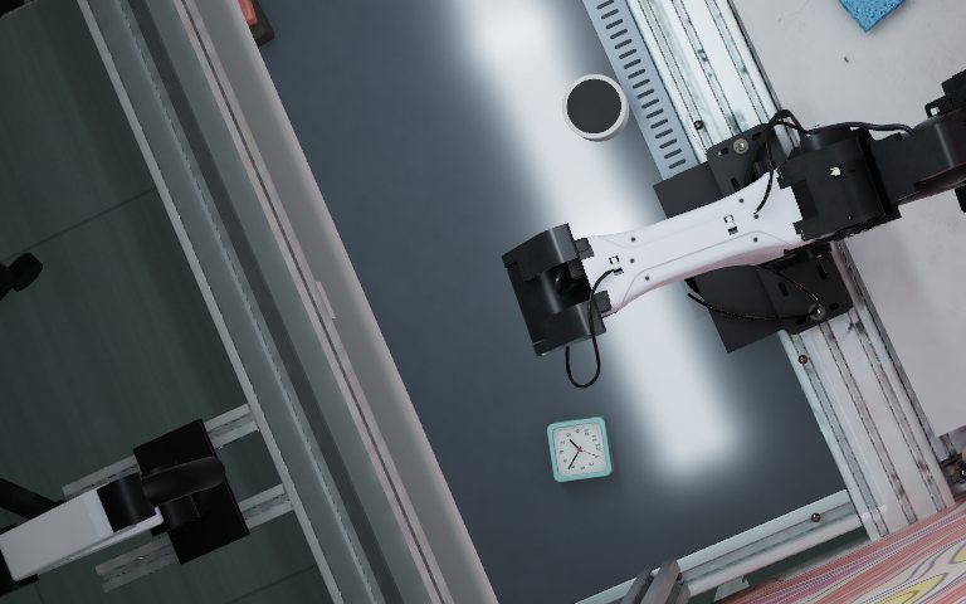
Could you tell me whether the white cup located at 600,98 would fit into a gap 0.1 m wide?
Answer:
yes
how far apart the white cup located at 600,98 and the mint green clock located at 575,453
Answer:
roughly 0.35 m
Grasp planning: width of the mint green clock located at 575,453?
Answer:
roughly 0.06 m
